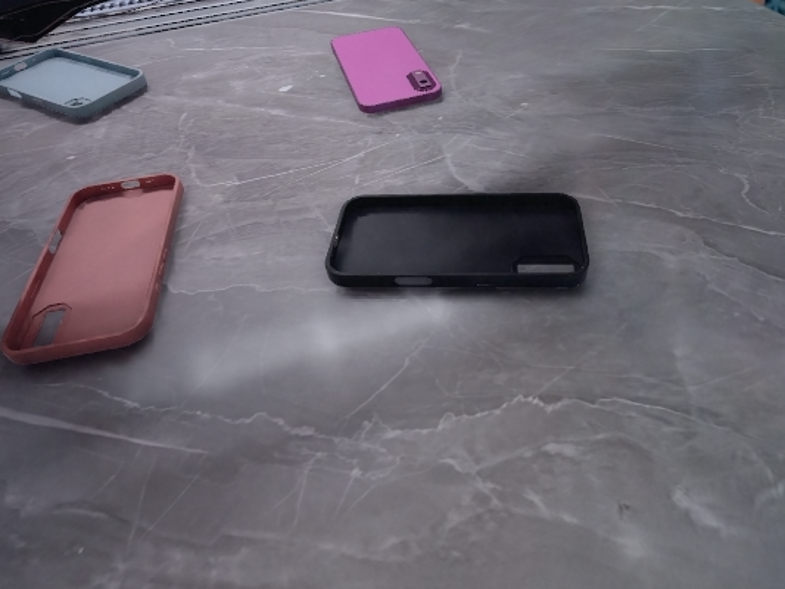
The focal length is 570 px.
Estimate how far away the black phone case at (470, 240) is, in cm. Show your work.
True span: about 15.5 cm
Edge pixels: (331, 240), (585, 240)
Span in pixels = 585 - 331 = 254 px
Distance from the camera = focal length * true span / span in pixels = 570 * 15.5 / 254 = 34.8 cm
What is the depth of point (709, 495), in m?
0.231
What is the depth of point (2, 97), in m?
0.525
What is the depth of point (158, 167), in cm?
42.7
